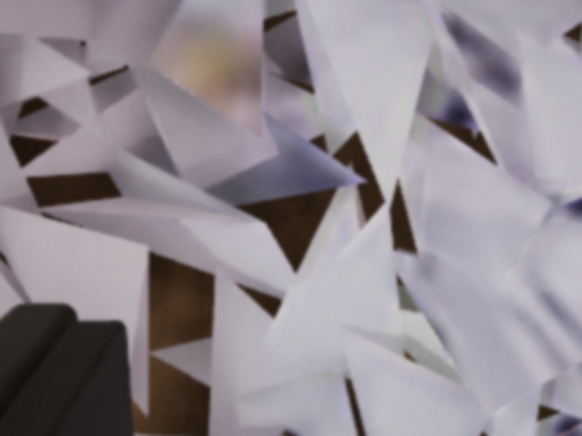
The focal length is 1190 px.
pixel (x=116, y=244) camera range:
5 inches
pixel (x=382, y=421) distance from viewpoint:
5 inches
pixel (x=254, y=378) depth:
5 inches
pixel (x=429, y=36) z-depth:
5 inches
pixel (x=236, y=12) distance from viewpoint:
4 inches
pixel (x=22, y=173) depth value:
5 inches
